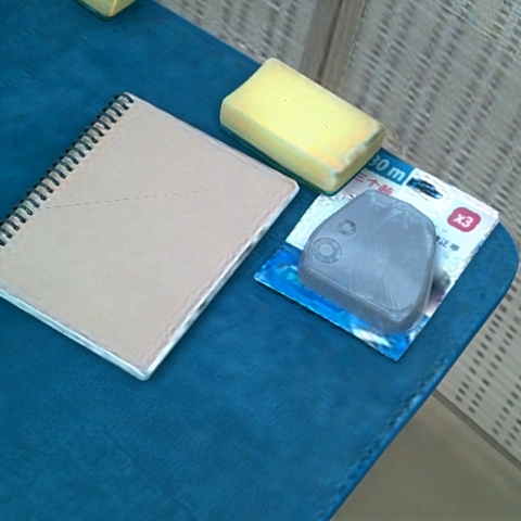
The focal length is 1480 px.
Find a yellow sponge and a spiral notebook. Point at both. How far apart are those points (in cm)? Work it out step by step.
Yellow sponge: pixel (330, 152), depth ≈ 113.6 cm
Spiral notebook: pixel (192, 198), depth ≈ 111.7 cm
Difference across the image ≈ 11.0 cm
Depth difference = 113.6 - 111.7 = 1.9 cm
Total distance = √(difference across the image² + depth difference²) = √(11.0² + 1.9²) = 11.2 cm
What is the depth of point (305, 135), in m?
1.14
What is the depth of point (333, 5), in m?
1.66
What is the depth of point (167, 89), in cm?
119.0
